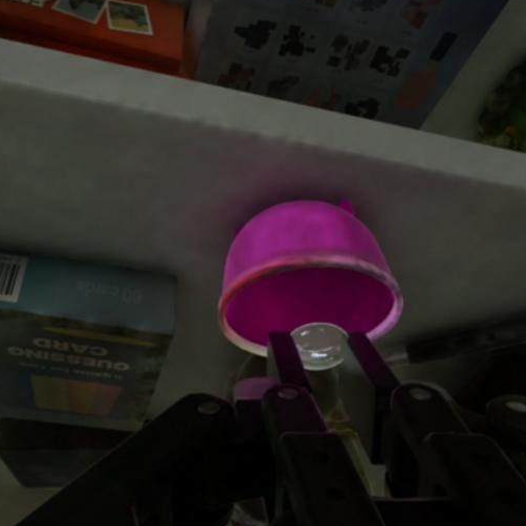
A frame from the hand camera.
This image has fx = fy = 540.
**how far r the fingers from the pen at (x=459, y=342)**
Approximately 110 millimetres

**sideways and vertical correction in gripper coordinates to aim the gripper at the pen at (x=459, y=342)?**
Right by 80 millimetres, then down by 25 millimetres

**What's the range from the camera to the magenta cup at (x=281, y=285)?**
Approximately 208 millimetres

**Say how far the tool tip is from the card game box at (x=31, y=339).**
Approximately 105 millimetres

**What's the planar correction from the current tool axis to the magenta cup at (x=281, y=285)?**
Left by 5 millimetres, then up by 11 millimetres

